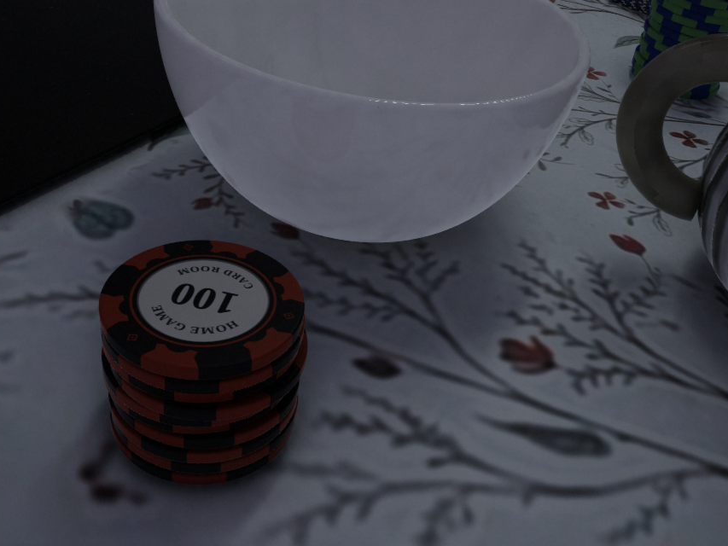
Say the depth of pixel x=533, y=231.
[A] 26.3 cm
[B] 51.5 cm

[A] 26.3 cm

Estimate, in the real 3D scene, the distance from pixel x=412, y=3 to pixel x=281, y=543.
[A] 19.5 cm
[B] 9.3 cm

[A] 19.5 cm

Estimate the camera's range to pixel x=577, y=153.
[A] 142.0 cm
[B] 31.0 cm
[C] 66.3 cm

[B] 31.0 cm

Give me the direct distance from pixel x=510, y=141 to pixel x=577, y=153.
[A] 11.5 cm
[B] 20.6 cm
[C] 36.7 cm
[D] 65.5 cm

[A] 11.5 cm

